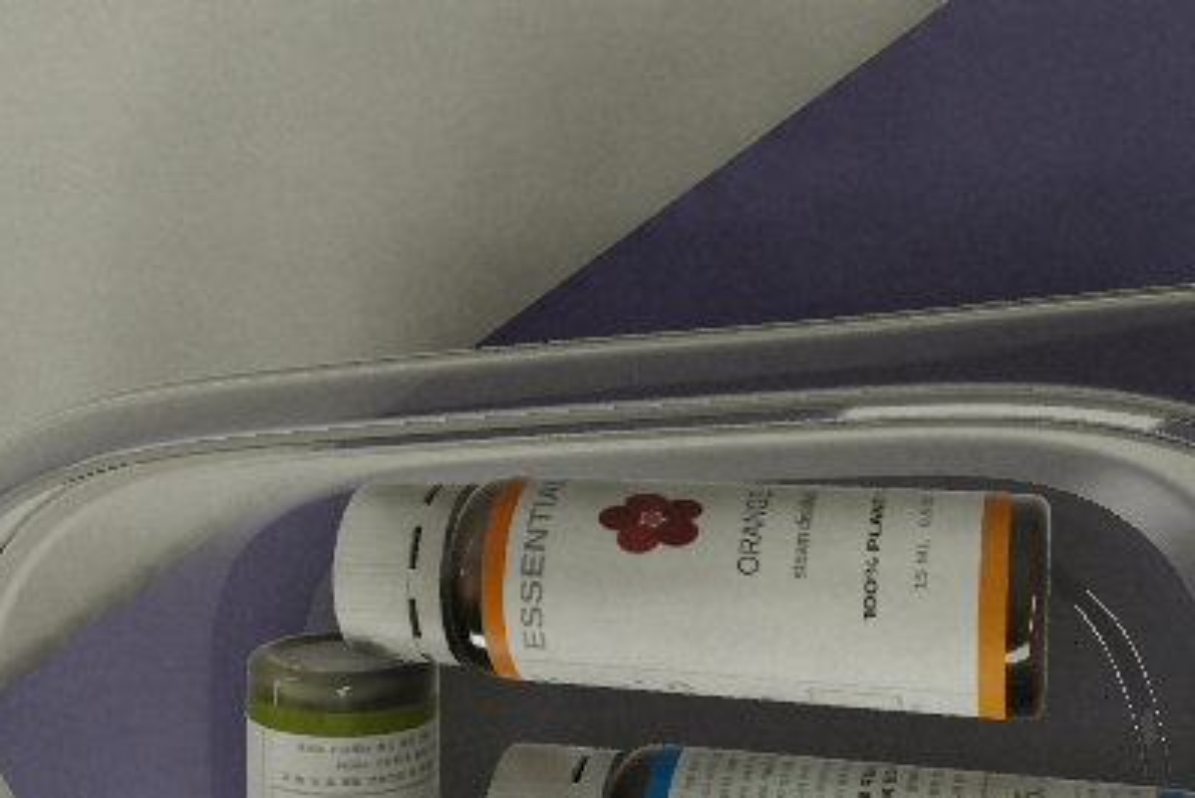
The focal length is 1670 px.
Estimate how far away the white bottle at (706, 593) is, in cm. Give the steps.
Actual size ~ 6.3 cm
Edges: (446, 584), (1046, 607)
Size in the image = sqrt((1046 - 446)**2 + (607 - 584)**2) = 600 px
Depth = focal length * actual size / size in the image = 1670 * 6.3 / 600 = 17.5 cm
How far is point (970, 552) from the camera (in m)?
0.17
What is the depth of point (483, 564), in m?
0.19
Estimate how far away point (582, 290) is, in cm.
20.4
